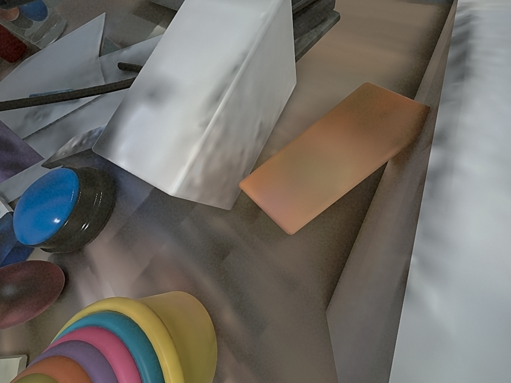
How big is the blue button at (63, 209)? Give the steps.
True span ≈ 7.7 cm
Edge pixels: (63, 167), (63, 252)
Span in the image = 252 − 167 = 85 px
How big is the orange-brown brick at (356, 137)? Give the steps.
True span ≈ 8.6 cm
Edge pixels: (264, 211), (407, 97)
Span in the image = √((407 − 264)² + (211 − 97)²) = 183 px
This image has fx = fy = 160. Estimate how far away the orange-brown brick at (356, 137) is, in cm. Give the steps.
Distance = focal length × true span ÷ span in the image = 160 × 8.6 ÷ 183 = 7.5 cm
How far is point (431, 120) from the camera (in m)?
0.06
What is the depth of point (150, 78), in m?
0.09
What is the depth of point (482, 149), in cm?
5.2
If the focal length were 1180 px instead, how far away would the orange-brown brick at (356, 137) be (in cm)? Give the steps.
Distance = focal length × true span ÷ span in the image = 1180 × 8.6 ÷ 183 = 55.5 cm
